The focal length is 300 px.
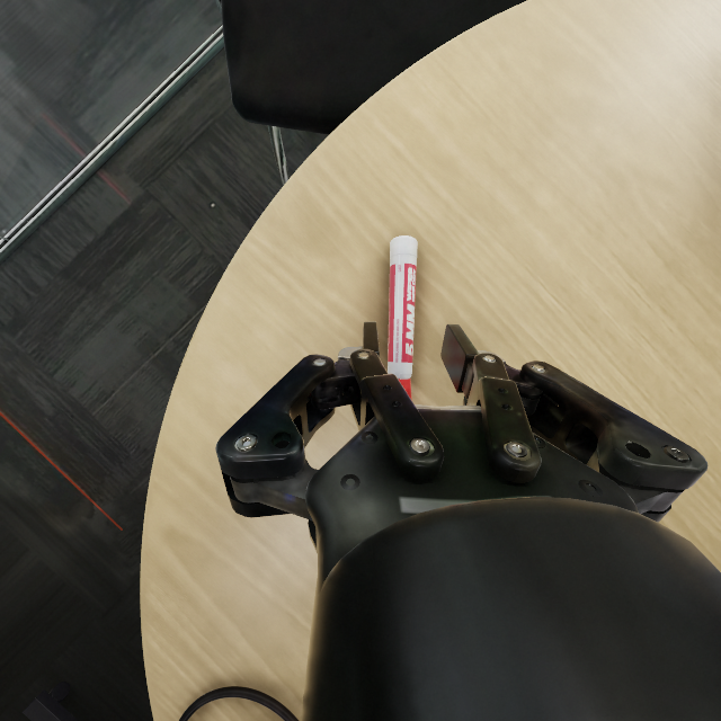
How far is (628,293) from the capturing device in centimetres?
21.2

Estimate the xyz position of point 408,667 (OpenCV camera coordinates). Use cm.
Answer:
(0.5, 3.4, 3.3)

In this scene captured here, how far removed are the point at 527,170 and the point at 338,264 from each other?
15.0 centimetres

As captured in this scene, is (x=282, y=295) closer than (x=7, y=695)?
Yes

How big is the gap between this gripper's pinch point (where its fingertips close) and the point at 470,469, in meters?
0.103

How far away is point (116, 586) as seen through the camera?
3.096 ft

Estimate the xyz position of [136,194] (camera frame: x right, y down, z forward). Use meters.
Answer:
(-0.708, -0.526, 0.937)

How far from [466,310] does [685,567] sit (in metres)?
0.187

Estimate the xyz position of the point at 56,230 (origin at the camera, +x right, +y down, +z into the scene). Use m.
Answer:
(-0.955, -0.409, 0.932)

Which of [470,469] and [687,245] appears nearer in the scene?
[470,469]

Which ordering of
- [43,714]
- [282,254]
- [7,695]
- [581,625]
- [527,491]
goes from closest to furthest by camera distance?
[581,625] → [527,491] → [282,254] → [43,714] → [7,695]

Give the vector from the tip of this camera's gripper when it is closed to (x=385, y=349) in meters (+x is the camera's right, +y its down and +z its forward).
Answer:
(-0.010, 0.006, 0.037)

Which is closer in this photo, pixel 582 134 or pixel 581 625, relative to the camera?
pixel 581 625

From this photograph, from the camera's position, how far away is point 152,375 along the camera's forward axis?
37.10 inches

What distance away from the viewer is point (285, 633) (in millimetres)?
210

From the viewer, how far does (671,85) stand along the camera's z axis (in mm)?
211

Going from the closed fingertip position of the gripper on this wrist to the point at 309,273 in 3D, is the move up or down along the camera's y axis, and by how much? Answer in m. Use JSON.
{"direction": "up", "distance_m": 0.048}

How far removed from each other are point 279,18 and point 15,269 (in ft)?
3.623

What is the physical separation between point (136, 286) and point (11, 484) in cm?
73.8

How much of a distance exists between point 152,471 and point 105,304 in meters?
1.016

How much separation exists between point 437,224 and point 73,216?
4.107ft

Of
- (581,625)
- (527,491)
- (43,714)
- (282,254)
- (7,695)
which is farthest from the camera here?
(7,695)

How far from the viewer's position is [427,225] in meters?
0.210

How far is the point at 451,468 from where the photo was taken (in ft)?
0.263

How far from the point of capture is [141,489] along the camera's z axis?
3.097ft

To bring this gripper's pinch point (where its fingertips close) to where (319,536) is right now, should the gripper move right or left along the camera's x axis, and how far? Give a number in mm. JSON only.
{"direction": "left", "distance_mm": 37}

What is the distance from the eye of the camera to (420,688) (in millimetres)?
31
